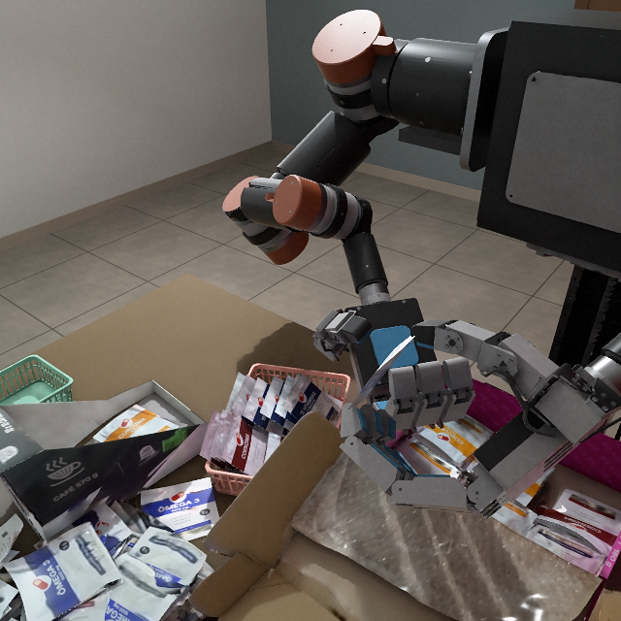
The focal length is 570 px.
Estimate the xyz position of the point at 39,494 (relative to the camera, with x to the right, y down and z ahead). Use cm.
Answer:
(-31.6, 21.4, 66.1)

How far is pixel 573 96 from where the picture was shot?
68.8 centimetres

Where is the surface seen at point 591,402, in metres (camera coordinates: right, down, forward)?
(0.199, 0.065, 0.402)

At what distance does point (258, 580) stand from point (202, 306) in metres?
0.624

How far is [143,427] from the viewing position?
2.781 feet

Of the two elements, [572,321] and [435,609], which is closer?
[435,609]

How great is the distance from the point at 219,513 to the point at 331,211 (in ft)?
1.417

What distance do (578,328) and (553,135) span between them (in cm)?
53.1

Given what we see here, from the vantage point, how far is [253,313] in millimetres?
1146

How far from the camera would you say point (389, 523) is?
661 mm

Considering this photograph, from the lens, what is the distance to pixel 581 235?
755mm

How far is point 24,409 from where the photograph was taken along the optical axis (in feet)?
2.458

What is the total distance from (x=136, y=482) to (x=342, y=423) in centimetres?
38.8

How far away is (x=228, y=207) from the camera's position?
0.994 m

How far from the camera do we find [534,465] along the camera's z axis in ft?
1.439

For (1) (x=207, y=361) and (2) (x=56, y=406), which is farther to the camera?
(1) (x=207, y=361)

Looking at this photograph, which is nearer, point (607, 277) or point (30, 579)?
point (30, 579)

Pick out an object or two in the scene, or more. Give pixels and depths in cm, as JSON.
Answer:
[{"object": "black display carton", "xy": [42, 456], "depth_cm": 64.9}, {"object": "sachet", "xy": [219, 448], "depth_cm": 76.7}]
